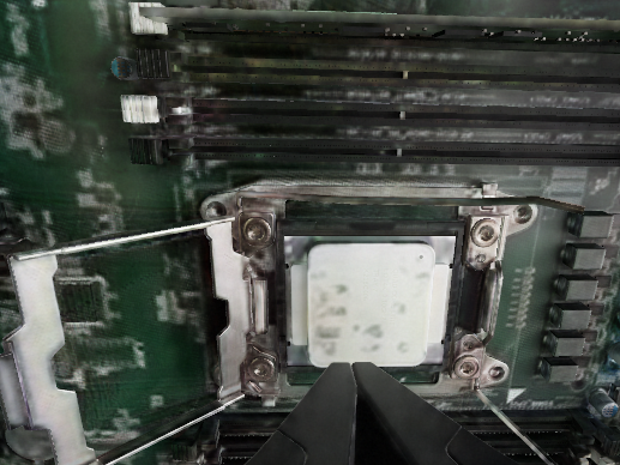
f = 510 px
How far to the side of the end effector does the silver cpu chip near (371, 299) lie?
0.4 inches to the right
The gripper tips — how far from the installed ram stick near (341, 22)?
3.1 inches
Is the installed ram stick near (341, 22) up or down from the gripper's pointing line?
up
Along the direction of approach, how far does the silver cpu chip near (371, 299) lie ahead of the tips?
2.1 inches
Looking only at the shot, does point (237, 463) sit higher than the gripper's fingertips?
no
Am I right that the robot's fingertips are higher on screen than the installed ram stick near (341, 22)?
no
